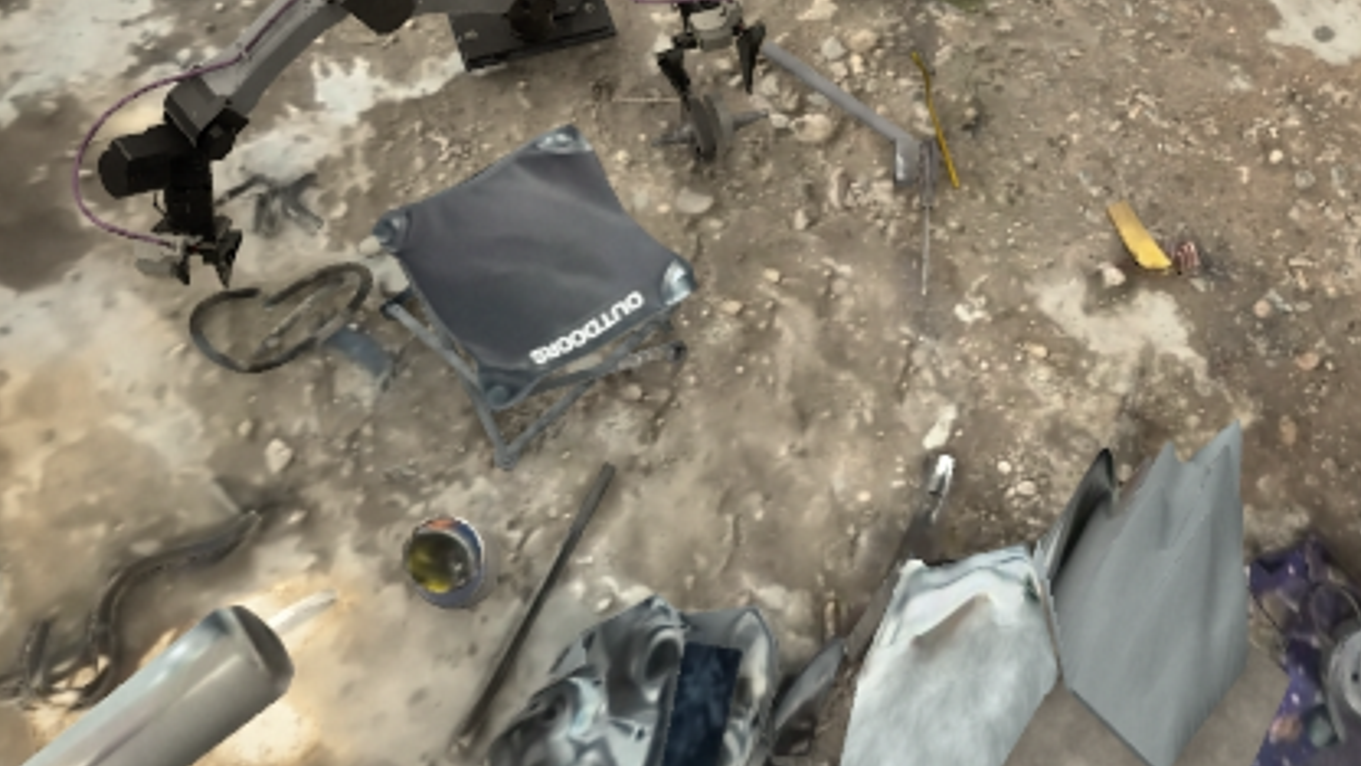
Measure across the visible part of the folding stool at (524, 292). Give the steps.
Real span ≈ 30.8 cm
Edges: (433, 350), (636, 222)
Apparent span = √((636 − 433)² + (350 − 222)²) = 240 px
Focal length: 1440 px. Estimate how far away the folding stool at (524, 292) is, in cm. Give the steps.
Distance = focal length × real span / apparent span = 1440 × 30.8 / 240 = 184.8 cm
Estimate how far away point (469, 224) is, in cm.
177.9
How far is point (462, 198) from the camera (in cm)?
178.3
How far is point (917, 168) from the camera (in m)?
2.088
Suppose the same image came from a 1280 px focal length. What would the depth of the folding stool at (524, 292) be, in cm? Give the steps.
Distance = focal length × real span / apparent span = 1280 × 30.8 / 240 = 164.3 cm
